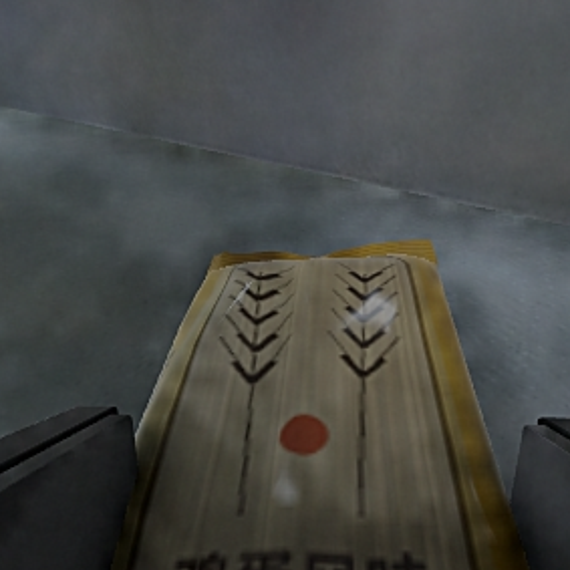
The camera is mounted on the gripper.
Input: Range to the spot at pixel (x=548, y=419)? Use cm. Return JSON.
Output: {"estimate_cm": 5.3}
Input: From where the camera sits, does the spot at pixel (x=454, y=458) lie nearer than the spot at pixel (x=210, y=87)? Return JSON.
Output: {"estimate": true}
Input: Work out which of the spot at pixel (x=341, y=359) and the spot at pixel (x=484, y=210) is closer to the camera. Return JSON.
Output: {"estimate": "spot at pixel (x=341, y=359)"}
